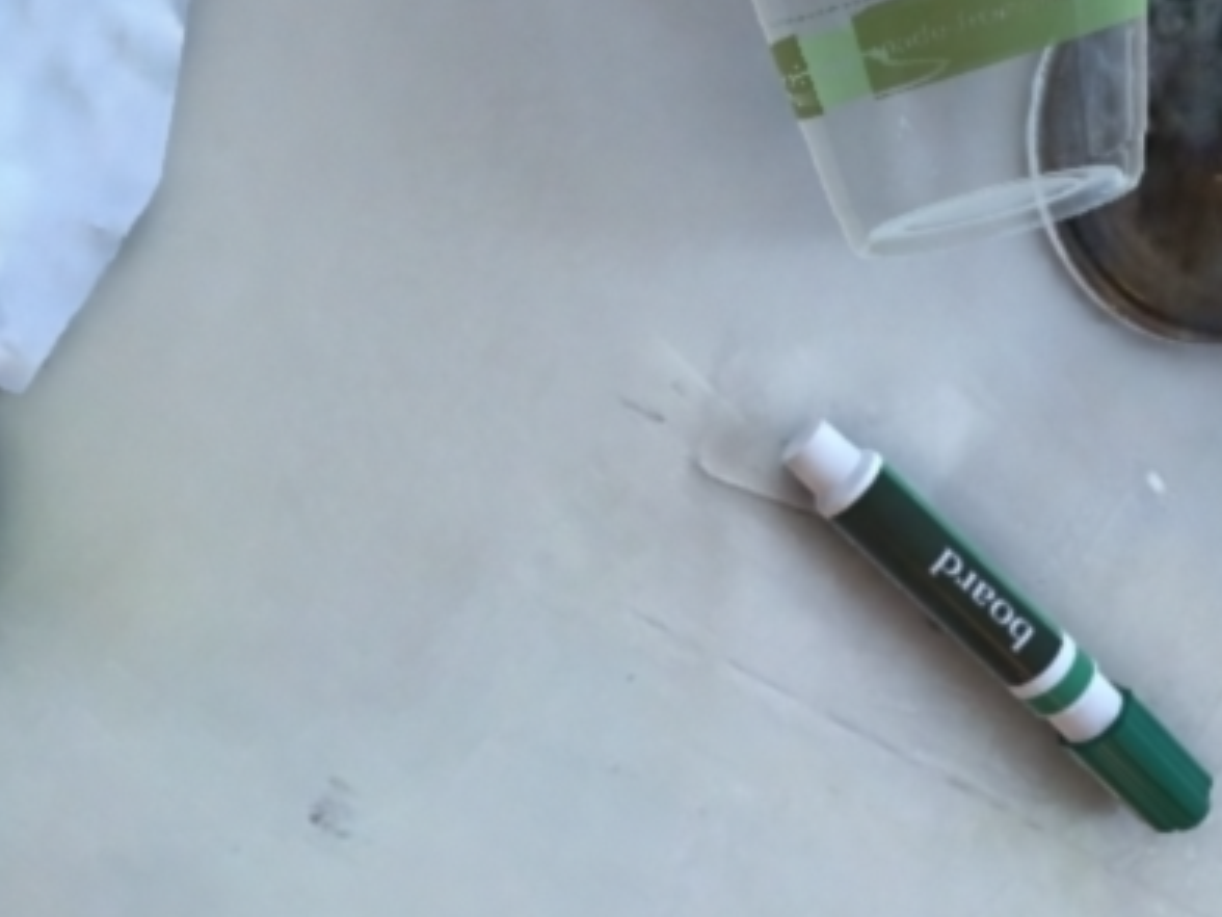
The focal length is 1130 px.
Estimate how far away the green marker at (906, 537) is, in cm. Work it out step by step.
Actual span: about 9.4 cm
Edges: (795, 433), (1108, 726)
Apparent span = sqrt((1108 - 795)^2 + (726 - 433)^2) = 429 px
Distance = focal length * actual span / apparent span = 1130 * 9.4 / 429 = 24.8 cm
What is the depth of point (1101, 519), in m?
0.259
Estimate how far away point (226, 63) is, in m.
0.224
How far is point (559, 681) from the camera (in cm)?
24.7
